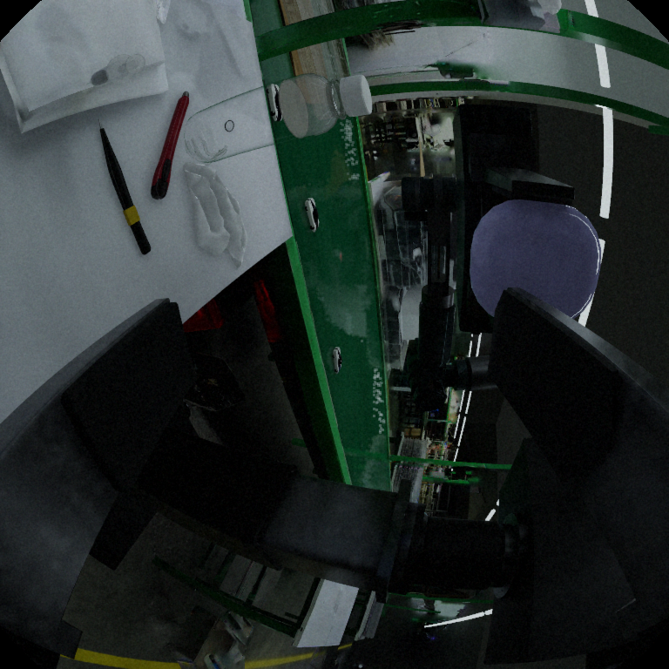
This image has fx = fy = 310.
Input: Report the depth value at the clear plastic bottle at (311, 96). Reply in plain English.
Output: I'd say 20cm.
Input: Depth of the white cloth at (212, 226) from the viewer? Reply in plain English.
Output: Roughly 30cm.
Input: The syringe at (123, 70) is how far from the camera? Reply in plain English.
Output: 9cm, roughly.
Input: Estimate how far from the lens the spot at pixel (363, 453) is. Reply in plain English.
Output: It's about 124cm away.
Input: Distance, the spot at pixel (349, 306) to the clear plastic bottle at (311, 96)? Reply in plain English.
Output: Around 74cm, point to point.
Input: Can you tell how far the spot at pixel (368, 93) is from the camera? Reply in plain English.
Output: Estimated at 21cm.
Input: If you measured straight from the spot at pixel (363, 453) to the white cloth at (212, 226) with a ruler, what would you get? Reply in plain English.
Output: My estimate is 115cm.
